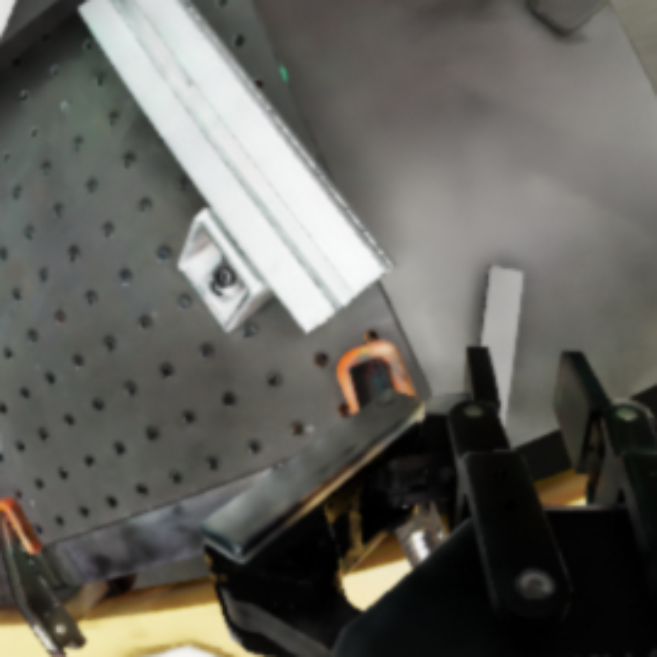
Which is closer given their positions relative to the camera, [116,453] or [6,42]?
[6,42]

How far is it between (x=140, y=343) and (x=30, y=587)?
19.1 centimetres

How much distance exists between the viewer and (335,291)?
0.689ft

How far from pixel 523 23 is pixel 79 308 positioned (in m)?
0.263

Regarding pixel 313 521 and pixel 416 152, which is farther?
pixel 416 152

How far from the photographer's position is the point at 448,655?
65 millimetres

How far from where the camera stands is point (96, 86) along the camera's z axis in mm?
250

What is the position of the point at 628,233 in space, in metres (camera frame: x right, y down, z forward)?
(0.135, -0.043, 0.217)

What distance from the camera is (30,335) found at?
0.282 meters

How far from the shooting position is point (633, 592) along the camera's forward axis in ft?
0.228

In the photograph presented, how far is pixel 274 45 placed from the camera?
23.9cm

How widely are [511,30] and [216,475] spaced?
0.848 feet

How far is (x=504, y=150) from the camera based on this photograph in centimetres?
22.4

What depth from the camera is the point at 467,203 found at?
23.1 centimetres

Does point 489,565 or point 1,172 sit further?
point 1,172

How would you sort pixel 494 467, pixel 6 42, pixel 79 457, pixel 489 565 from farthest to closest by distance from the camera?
pixel 79 457
pixel 6 42
pixel 494 467
pixel 489 565

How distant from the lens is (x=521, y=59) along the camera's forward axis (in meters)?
0.215

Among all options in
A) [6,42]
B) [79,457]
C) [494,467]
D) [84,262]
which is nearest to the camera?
[494,467]

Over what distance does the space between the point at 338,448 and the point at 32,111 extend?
0.272 metres

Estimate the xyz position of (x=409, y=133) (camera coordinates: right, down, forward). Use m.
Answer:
(0.035, -0.088, 0.232)

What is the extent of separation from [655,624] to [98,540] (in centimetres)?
32.8

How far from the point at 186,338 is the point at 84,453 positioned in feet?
0.330

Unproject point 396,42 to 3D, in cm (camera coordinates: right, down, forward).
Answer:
(2.8, -13.2, 22.6)
